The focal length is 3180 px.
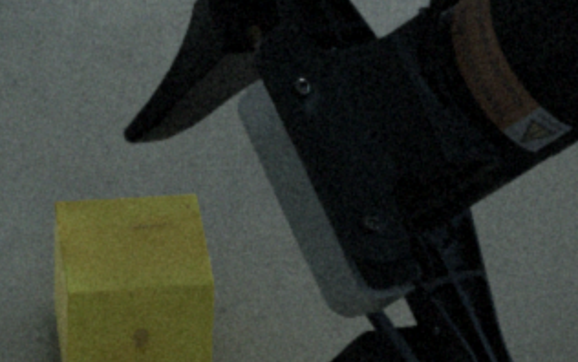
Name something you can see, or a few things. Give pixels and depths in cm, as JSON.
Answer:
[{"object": "yellow cube", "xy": [139, 337], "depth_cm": 130.7}]

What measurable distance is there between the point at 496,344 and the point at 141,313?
0.984 feet

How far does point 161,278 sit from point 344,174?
359 mm

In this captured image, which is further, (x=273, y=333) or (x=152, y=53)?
(x=152, y=53)

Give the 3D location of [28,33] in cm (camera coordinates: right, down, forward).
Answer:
(-12.6, -7.1, 153.1)

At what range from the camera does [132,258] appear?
1.31m

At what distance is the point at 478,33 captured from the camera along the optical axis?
38.40 inches

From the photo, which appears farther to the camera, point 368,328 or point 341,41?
point 368,328

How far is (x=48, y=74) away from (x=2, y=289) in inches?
6.34

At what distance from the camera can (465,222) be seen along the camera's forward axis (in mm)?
1047

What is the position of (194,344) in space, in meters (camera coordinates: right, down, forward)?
(-0.039, 0.068, 1.314)

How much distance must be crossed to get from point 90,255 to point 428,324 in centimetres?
31.9

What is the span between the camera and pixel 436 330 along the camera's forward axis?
1009 mm

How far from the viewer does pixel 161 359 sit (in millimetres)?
1317

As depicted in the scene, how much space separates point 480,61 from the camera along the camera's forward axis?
97.4 cm

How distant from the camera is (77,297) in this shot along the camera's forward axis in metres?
1.29

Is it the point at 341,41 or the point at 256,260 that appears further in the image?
the point at 256,260

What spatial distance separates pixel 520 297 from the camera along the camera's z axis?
139.1 centimetres
